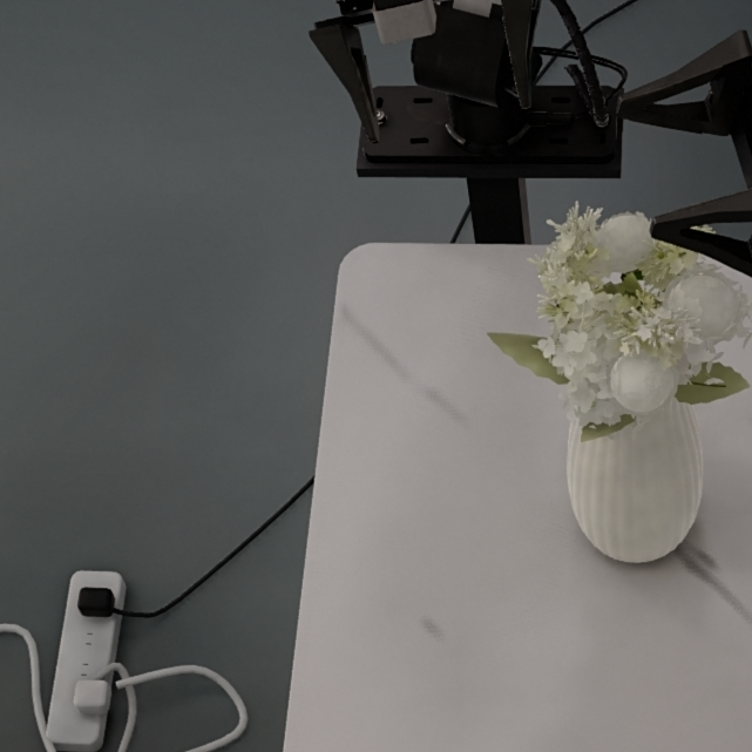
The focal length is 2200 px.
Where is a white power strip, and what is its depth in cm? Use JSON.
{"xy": [70, 724], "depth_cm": 233.1}
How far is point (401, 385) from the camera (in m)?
1.662
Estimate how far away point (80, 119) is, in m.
2.741
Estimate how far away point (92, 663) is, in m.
2.362
